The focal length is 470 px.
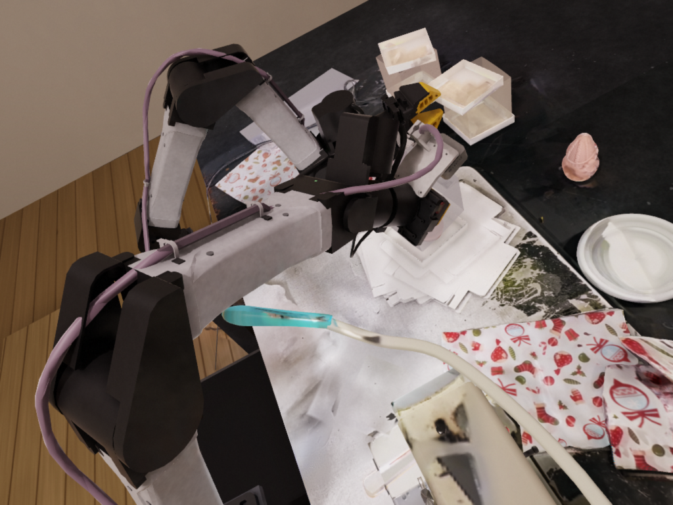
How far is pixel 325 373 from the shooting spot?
2.315ft

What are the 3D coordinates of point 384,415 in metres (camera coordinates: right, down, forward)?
(0.065, 0.224, 0.643)

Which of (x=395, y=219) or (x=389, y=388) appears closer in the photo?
(x=395, y=219)

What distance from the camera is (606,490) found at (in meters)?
0.52

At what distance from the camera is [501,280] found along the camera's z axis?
70.8cm

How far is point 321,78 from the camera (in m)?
1.20

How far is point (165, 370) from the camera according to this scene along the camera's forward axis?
0.969ft

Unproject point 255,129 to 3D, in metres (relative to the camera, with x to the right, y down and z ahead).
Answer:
(-0.199, -0.305, 1.160)

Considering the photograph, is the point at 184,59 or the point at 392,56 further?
the point at 392,56

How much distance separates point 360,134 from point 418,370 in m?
0.35

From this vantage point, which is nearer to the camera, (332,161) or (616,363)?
(332,161)

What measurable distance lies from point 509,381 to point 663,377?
0.17 m

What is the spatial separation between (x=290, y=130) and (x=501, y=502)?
0.59m

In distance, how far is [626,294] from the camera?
645mm

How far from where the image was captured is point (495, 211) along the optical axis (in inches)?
30.29

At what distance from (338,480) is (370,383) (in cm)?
13.6

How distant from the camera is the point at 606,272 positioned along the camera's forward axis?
0.69 meters
